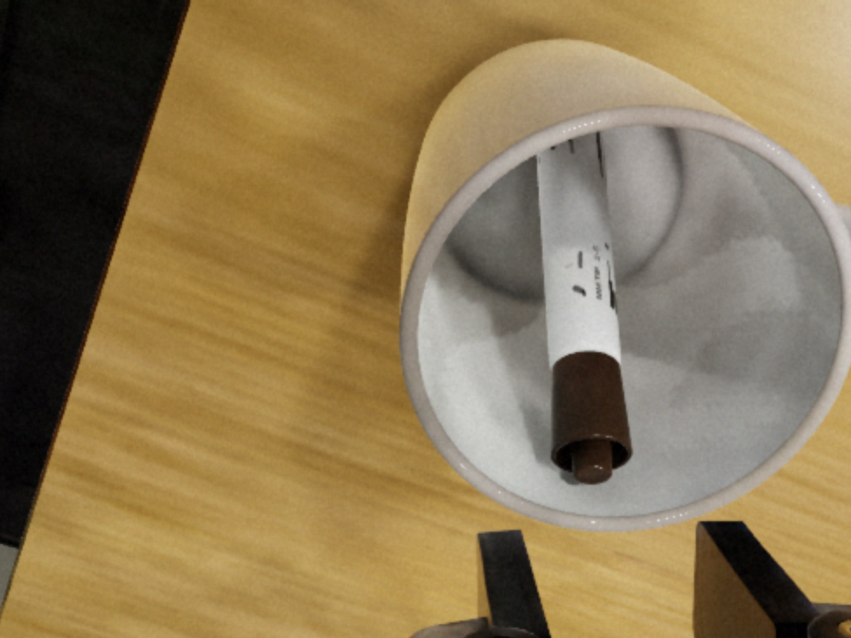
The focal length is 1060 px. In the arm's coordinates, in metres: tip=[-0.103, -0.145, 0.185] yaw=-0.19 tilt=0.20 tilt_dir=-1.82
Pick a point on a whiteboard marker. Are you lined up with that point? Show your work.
Whiteboard marker: pixel (562, 173)
Where the gripper would land: (512, 252)
Offset right in the image ≈ 0.009 m
Offset up in the image ≈ 0.034 m
Image right, in the arm's axes = (cos(yaw), sin(yaw)) = (cos(-0.19), sin(-0.19)) = (0.982, -0.189)
Image up, in the arm's axes = (-sin(yaw), cos(yaw)) = (0.189, 0.982)
Move = offset right × image right + offset up × image up = 0.009 × (0.982, -0.189) + 0.034 × (0.189, 0.982) = (0.015, 0.032) m
Goal = tip + move = (-0.103, -0.145) + (0.015, 0.032) = (-0.088, -0.113) m
Distance to move = √(0.015² + 0.032²) = 0.035 m
Lined up (within 0.02 m)? 0.035 ≥ 0.02, so no
